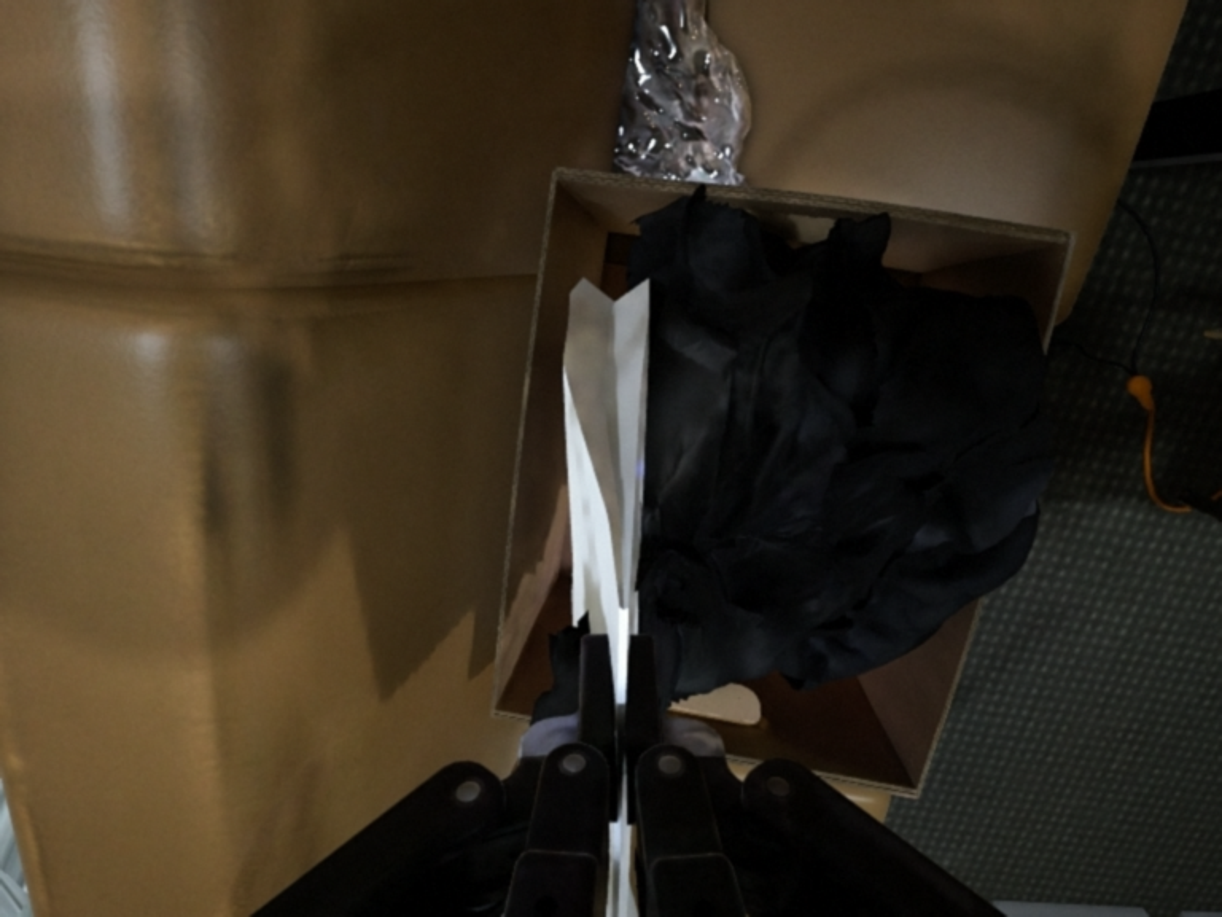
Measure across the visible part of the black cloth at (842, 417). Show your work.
Actual size ~ 30.4 cm
Edges: (836, 221), (850, 677)
Apparent size = sqrt((850 - 836)**2 + (677 - 221)**2) = 456 px
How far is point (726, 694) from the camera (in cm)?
54.1
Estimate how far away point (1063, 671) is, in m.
1.39
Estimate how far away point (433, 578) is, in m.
0.45
